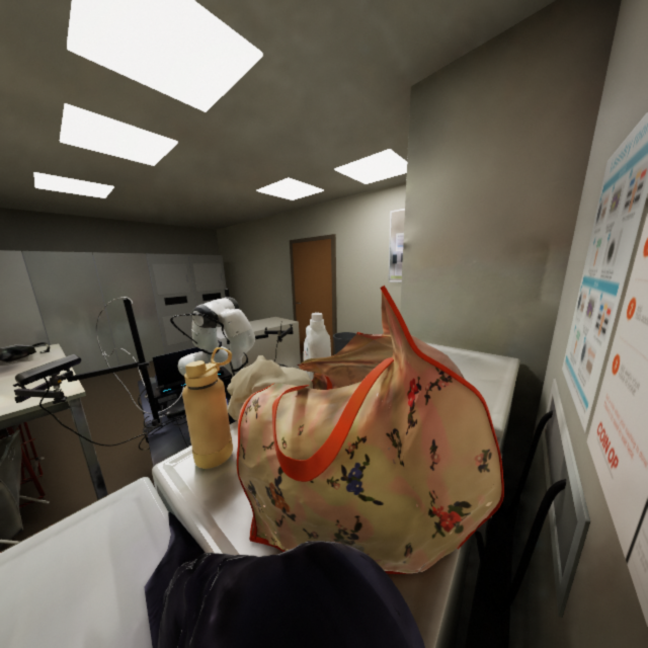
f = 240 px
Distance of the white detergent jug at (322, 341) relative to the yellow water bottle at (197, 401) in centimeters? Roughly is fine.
48
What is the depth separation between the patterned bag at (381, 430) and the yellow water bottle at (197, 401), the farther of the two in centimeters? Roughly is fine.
22
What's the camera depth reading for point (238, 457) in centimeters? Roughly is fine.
47
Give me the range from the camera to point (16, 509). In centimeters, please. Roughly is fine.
147
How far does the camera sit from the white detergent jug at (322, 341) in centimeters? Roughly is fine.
91
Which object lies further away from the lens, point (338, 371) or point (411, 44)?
point (411, 44)
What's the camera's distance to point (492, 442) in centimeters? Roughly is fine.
35
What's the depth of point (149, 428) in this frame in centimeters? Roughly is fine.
132
